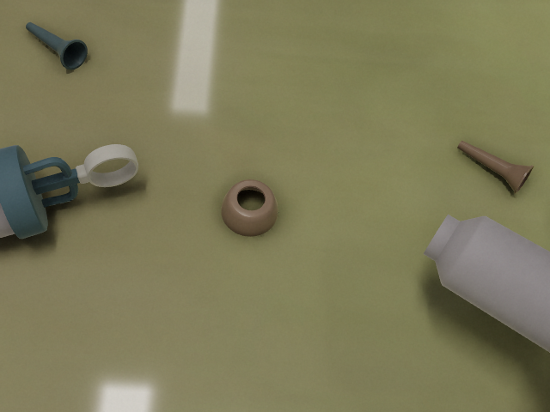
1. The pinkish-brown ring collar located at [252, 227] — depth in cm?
The range from the camera to the pinkish-brown ring collar located at [252, 227] is 39.8 centimeters.
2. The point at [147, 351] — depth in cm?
The range from the camera to the point at [147, 351] is 36.3 centimeters.
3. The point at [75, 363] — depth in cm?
The range from the camera to the point at [75, 363] is 35.5 centimeters.
